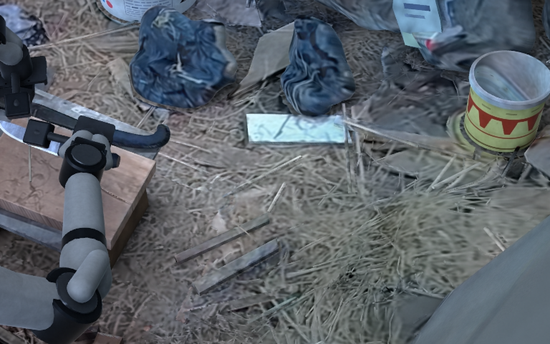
Q: The large black-handled knife at (143, 143) is how far from the camera? Roughly is fine.
A: 1.9 m
Q: distance from camera to the wooden batten at (230, 269)? Roughly is fine.
A: 2.0 m
Q: Does the camera see the dark blue bag at (314, 43) from a shorter distance than the grey slab at (21, 223)?
A: No
Q: From where the camera sits, does the point at (6, 195) lie nearer than the point at (86, 93)?
A: Yes
Q: how far is it the point at (307, 217) to the wooden batten at (230, 269)
Roughly is fine.
A: 0.2 m
